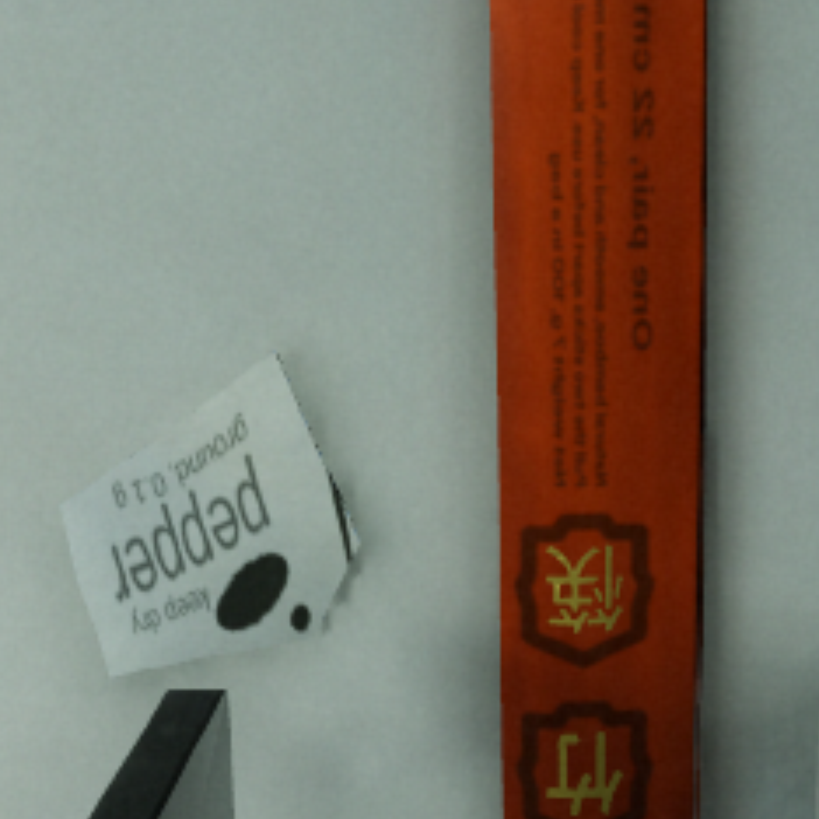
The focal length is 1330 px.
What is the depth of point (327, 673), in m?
0.192
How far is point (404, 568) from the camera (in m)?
0.188
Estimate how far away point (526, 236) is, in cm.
17.0
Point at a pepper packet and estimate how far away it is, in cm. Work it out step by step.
Position in the image: (194, 554)
Opposite edges: (81, 588), (332, 476)
Span in the image = √((332 − 81)² + (588 − 476)²) = 275 px
Real span ≈ 3.9 cm
Distance = focal length × real span / span in the image = 1330 × 3.9 / 275 = 18.9 cm
